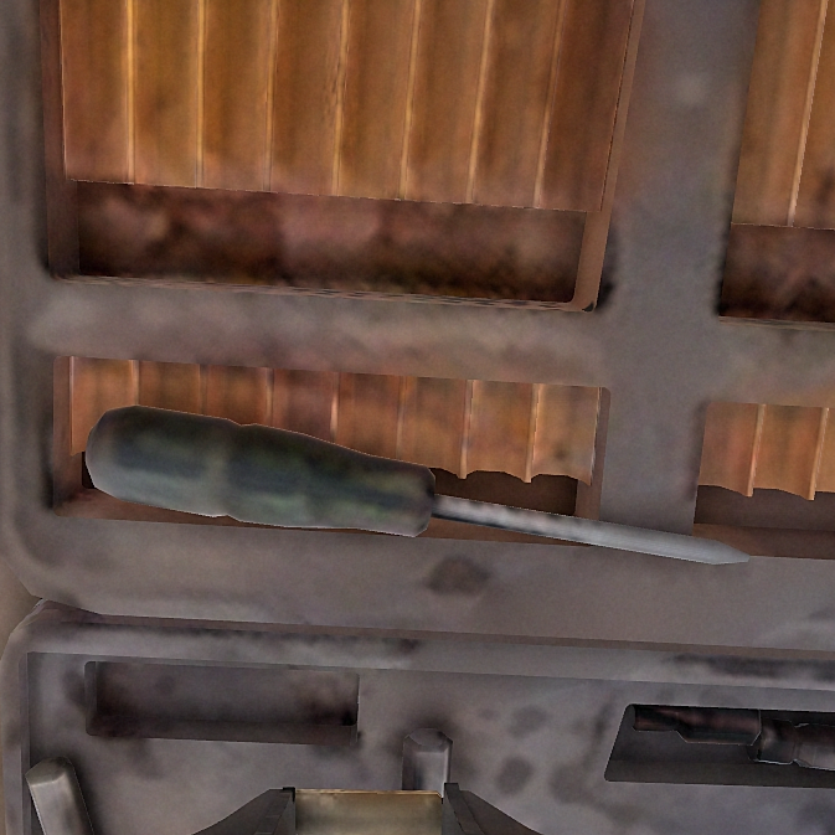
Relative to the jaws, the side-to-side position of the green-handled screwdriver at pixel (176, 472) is four centimetres left.
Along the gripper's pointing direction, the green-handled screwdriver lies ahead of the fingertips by three centimetres.
